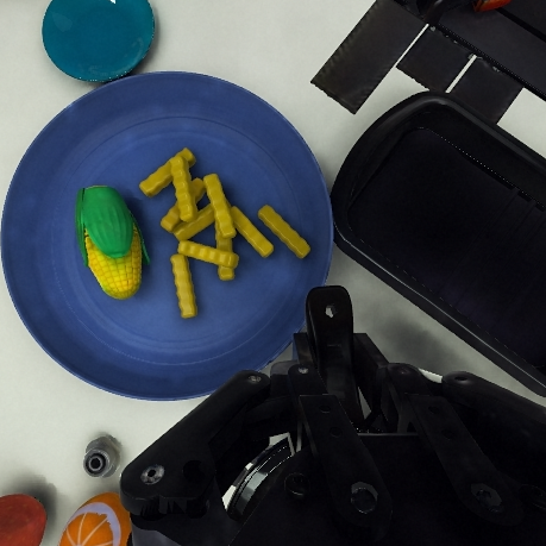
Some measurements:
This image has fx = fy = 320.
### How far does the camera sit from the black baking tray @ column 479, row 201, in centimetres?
Around 28.1cm.

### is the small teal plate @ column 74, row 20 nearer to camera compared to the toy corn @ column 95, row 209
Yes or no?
No.

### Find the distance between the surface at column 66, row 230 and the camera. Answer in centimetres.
Around 27.1cm.

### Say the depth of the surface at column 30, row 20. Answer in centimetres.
Around 30.0cm.

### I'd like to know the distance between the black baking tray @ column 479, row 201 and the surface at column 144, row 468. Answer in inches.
Around 12.2in.

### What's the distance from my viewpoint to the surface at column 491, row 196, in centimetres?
Around 28.1cm.

